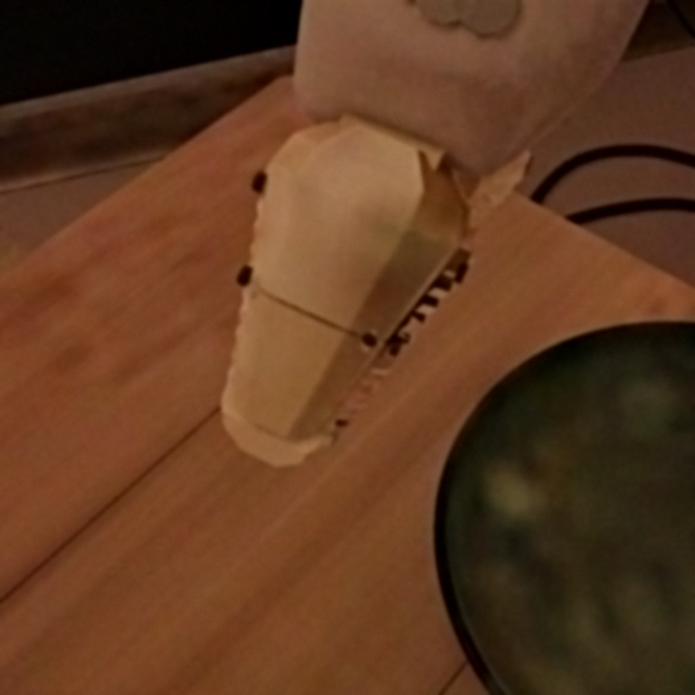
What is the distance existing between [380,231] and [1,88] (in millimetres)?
1126

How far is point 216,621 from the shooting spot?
38.0cm

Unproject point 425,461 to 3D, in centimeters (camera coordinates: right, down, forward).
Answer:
(3.4, 4.9, 42.2)

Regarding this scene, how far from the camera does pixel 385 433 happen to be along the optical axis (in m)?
0.431

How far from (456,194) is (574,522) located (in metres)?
0.190

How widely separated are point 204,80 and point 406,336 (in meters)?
1.087

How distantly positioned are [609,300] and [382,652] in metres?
0.206

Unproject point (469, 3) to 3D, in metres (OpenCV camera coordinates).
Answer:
(0.027, -0.076, 0.217)

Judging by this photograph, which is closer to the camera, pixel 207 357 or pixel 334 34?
pixel 334 34

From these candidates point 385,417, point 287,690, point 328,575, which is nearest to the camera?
point 287,690

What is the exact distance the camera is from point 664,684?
0.351 metres

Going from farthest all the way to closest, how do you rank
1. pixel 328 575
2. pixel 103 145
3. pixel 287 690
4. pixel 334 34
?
1. pixel 103 145
2. pixel 328 575
3. pixel 287 690
4. pixel 334 34

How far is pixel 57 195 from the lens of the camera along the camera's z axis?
1188mm

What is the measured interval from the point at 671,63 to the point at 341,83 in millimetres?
1197

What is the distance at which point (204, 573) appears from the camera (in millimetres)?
393

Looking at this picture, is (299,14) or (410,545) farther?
(299,14)

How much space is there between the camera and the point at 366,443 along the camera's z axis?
428mm

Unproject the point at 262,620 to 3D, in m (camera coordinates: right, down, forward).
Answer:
(-0.033, 0.106, 0.380)

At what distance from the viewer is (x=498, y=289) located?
0.480 m

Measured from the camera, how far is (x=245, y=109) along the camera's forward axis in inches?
22.44

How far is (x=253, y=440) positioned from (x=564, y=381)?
0.169 metres

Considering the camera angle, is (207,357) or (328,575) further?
(207,357)

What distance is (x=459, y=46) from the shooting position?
8.71 inches
